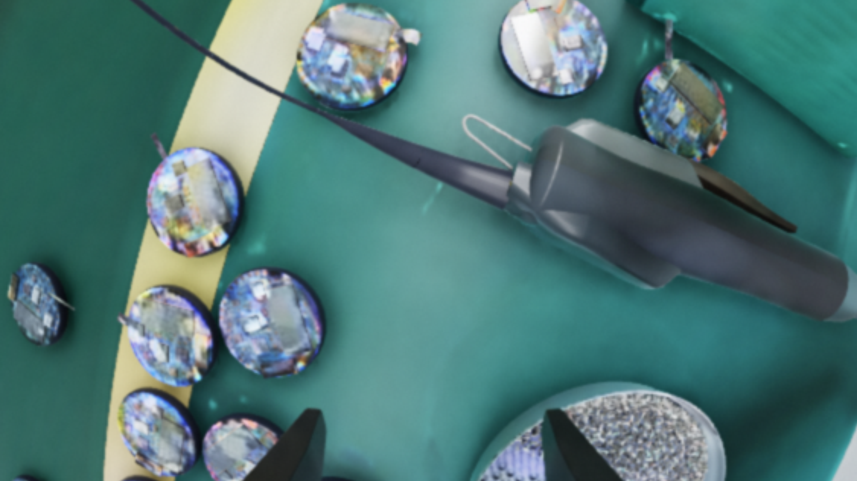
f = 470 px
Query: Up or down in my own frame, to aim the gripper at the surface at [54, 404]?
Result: down
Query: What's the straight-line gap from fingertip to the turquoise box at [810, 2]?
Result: 18.0 centimetres
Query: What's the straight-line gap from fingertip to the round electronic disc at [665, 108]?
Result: 14.8 centimetres
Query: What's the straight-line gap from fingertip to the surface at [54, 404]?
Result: 23.8 centimetres
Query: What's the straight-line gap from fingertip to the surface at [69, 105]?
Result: 23.8 centimetres
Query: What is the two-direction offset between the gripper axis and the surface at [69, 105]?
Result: 19.6 centimetres to the left and 6.7 centimetres up
